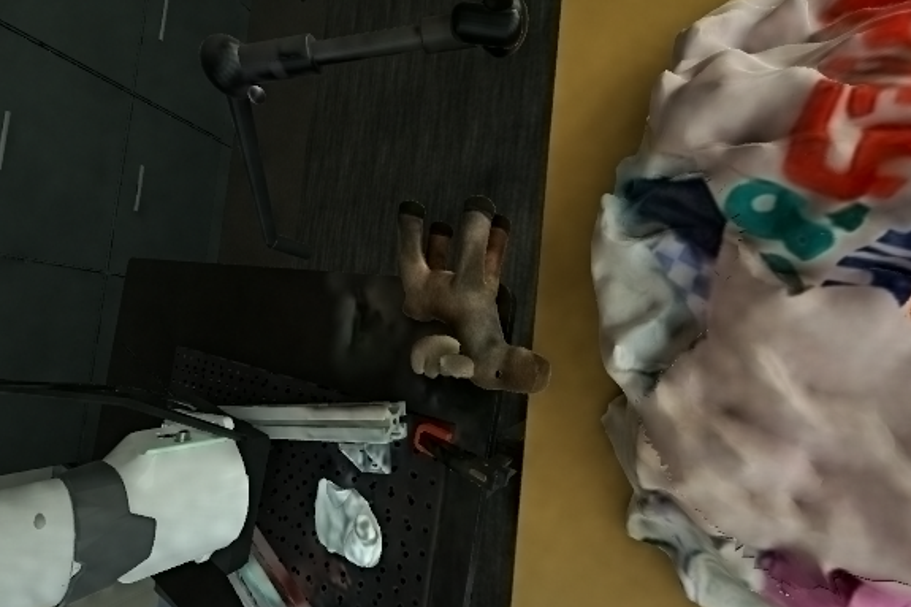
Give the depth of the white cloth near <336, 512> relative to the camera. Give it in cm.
40.2 centimeters
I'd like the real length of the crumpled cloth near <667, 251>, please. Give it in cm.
13.4 centimeters
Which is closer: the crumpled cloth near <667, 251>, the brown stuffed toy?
the crumpled cloth
